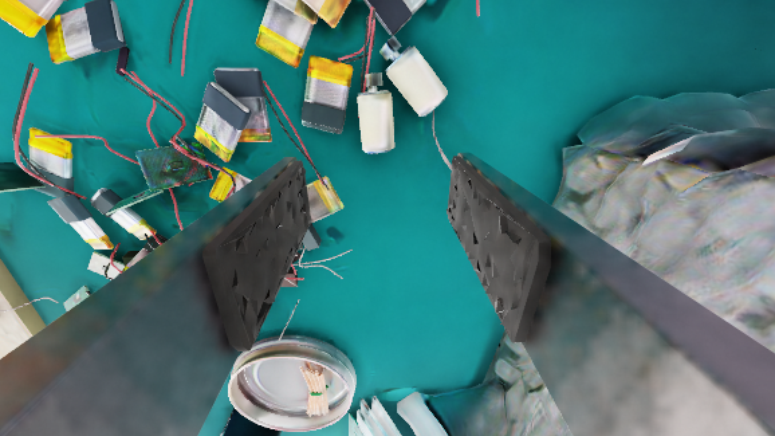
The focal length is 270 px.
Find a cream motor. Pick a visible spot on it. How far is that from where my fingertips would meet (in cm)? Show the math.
Where the fingertips would meet: pixel (378, 189), depth ≈ 9.1 cm
Cream motor: pixel (382, 110), depth ≈ 11.6 cm
Forward = object depth − fingertip depth = 11.6 − 9.1 = 2.5 cm
Right of the fingertips ≈ 0.1 cm
Down from the fingertips ≈ -3.5 cm
Straight-line distance = √(forward² + right² + down²) = √(2.5² + 0.1² + (-3.5)²) = 4.3 cm
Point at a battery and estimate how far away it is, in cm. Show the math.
Pixel: (331, 116)
Edge pixels: (305, 91), (347, 98)
Span in the image = √((347 − 305)² + (98 − 91)²) = 43 px
Physical span ≈ 1.9 cm
Depth = focal length × physical span ÷ span in the image = 270 × 1.9 ÷ 43 = 11.9 cm
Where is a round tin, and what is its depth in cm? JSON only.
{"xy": [302, 393], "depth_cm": 21.7}
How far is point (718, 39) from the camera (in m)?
0.123
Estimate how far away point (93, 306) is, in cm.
2.9
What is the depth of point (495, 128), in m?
0.137
